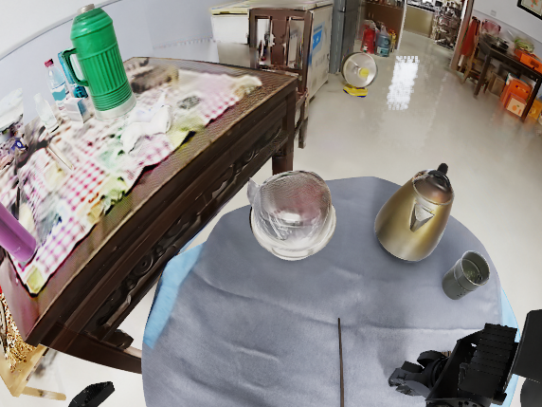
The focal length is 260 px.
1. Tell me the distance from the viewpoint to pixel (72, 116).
25.5 inches.
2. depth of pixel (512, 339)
6.4 inches.
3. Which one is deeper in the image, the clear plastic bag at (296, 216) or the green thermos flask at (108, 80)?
The green thermos flask.
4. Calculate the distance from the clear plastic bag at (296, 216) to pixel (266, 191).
3.1 inches.
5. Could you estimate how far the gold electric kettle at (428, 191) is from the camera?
17.0 inches.
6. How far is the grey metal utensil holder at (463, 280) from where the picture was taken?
17.0 inches.
